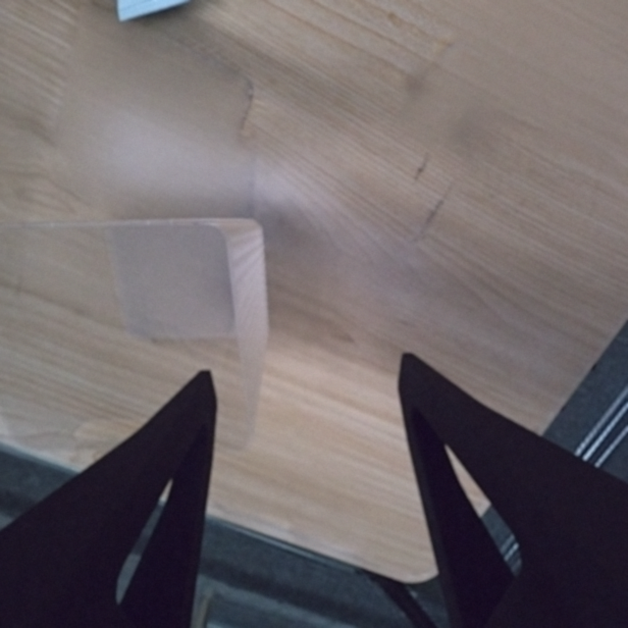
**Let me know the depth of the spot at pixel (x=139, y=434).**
approx. 0.078 m

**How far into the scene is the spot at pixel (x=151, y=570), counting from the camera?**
approx. 0.088 m

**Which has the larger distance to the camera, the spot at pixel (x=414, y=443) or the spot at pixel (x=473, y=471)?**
the spot at pixel (x=414, y=443)

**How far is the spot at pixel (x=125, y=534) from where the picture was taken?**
approx. 0.060 m

